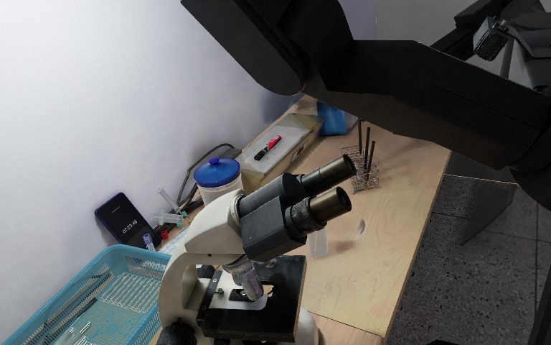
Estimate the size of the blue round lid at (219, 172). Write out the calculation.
Real span ≈ 11.5 cm
Edges: (193, 172), (240, 172)
Span in the image = 240 − 193 = 47 px
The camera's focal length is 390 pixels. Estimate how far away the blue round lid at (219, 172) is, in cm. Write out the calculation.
Distance from the camera = focal length × real span ÷ span in the image = 390 × 11.5 ÷ 47 = 95.4 cm
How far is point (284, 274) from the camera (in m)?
0.56
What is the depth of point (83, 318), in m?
0.79
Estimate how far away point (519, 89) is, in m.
0.42
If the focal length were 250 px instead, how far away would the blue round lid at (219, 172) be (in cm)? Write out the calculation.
Distance from the camera = focal length × real span ÷ span in the image = 250 × 11.5 ÷ 47 = 61.2 cm
